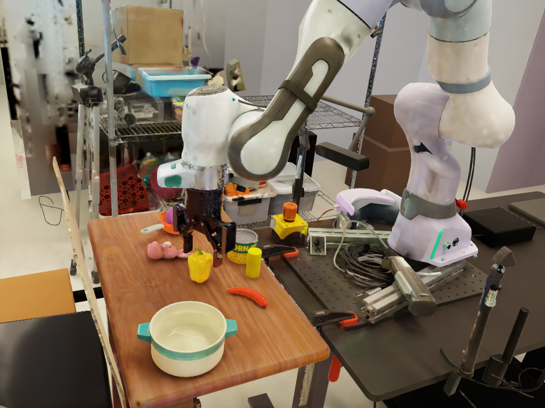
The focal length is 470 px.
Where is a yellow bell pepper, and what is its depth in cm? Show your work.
Pixel: (200, 260)
Endpoints: (195, 280), (202, 250)
Span in the image = √((202 − 195)² + (280 − 250)²) = 31 px
Actual span ≈ 6.3 cm
Depth = focal length × actual span / span in the image = 470 × 6.3 / 31 = 95.5 cm
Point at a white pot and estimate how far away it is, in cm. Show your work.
Pixel: (177, 343)
Endpoints: (154, 361), (221, 313)
Span in the image = √((221 − 154)² + (361 − 313)²) = 82 px
Actual span ≈ 13.2 cm
Depth = focal length × actual span / span in the image = 470 × 13.2 / 82 = 75.7 cm
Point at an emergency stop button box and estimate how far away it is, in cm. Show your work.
Pixel: (288, 222)
Endpoints: (286, 202), (291, 244)
Span in the image = √((291 − 286)² + (244 − 202)²) = 42 px
Actual span ≈ 11.1 cm
Depth = focal length × actual span / span in the image = 470 × 11.1 / 42 = 124.2 cm
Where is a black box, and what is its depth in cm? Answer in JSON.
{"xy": [504, 232], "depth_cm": 131.9}
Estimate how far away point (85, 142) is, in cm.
195.3
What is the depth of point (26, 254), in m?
2.319
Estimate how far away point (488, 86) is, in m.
0.926
